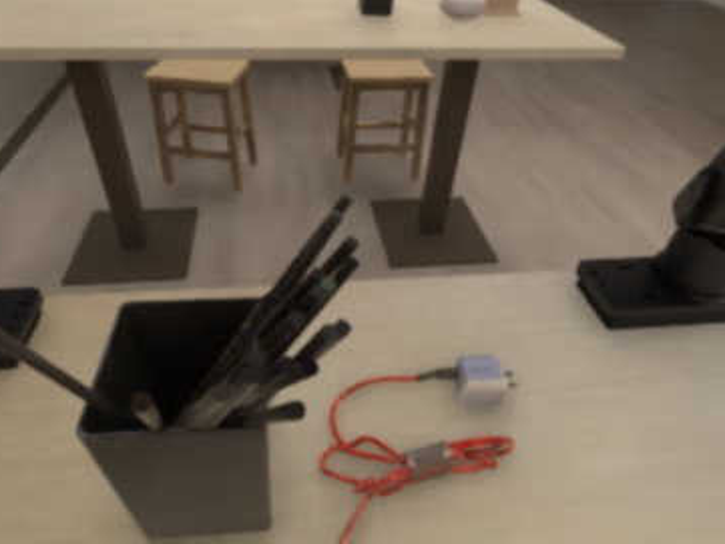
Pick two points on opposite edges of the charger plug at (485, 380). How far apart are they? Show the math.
Real size ≈ 4.1 cm
Edges: (454, 380), (507, 380)
Size in the image = 507 - 454 = 53 px
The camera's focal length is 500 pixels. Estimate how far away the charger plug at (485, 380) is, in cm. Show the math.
Depth = focal length × real size / size in the image = 500 × 4.1 / 53 = 38.7 cm
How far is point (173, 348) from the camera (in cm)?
31.8
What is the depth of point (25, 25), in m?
1.12
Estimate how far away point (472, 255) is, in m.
1.71
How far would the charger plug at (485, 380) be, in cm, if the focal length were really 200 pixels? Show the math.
Depth = focal length × real size / size in the image = 200 × 4.1 / 53 = 15.5 cm
